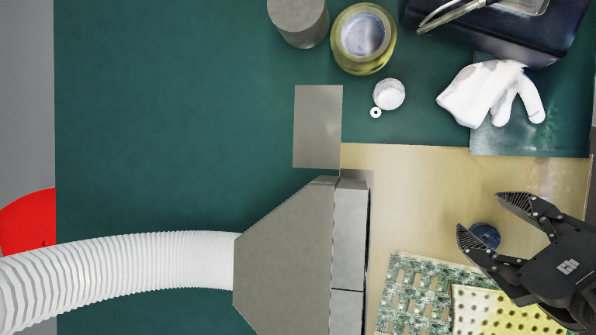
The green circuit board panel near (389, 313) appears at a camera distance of 20.9 in.
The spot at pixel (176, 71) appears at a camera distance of 22.7 in.
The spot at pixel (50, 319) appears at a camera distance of 60.9 in.
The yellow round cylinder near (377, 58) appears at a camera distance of 18.3 in.
